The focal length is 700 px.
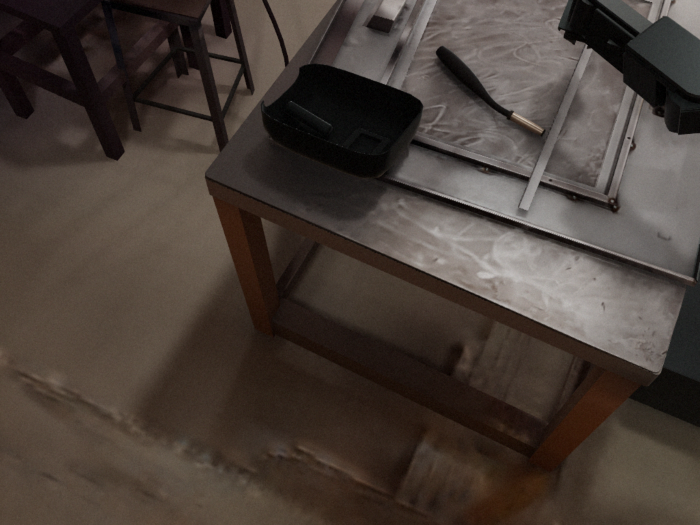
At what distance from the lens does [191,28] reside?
193.4 centimetres

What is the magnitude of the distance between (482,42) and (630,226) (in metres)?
0.552

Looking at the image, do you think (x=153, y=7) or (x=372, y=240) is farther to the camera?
(x=153, y=7)

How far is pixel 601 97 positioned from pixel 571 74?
84 millimetres

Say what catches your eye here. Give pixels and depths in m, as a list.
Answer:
- long silver metal strip (566, 100): 1.432 m
- black welding torch (449, 63): 1.479 m
- black curved shell (368, 140): 1.372 m

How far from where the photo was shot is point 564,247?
49.67 inches

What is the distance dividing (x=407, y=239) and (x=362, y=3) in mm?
657

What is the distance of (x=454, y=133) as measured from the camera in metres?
1.407

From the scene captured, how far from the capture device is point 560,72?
1.504 meters

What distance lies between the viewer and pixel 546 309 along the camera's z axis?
1194 mm

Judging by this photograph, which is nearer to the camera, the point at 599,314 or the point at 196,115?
the point at 599,314

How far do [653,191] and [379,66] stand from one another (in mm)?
614

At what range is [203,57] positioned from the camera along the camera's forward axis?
2.005m

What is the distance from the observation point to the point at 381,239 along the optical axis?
126.8cm

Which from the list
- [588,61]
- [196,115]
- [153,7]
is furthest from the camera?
[196,115]

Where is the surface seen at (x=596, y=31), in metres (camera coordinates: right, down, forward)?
(0.417, -0.392, 1.178)

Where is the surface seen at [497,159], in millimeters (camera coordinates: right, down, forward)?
(291, -202, 1366)

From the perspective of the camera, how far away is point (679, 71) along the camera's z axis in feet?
3.418
